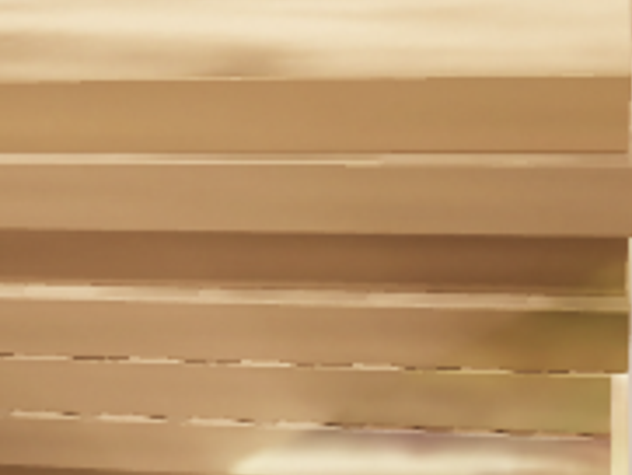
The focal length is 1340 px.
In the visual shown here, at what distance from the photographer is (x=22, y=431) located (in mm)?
211

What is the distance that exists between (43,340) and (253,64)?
0.06 meters

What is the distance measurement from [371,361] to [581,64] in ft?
0.18

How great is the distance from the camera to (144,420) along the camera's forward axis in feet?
0.67

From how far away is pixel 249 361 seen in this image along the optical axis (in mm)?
195

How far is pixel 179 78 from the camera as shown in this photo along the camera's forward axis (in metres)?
0.17

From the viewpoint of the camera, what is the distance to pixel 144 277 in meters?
0.19

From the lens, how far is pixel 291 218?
0.582 ft

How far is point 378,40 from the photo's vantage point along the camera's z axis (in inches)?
6.74

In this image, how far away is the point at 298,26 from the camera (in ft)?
0.58

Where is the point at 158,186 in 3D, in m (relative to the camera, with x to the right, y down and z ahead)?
(-0.021, -0.007, 0.178)

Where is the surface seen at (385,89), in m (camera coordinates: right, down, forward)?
(0.009, -0.018, 0.165)

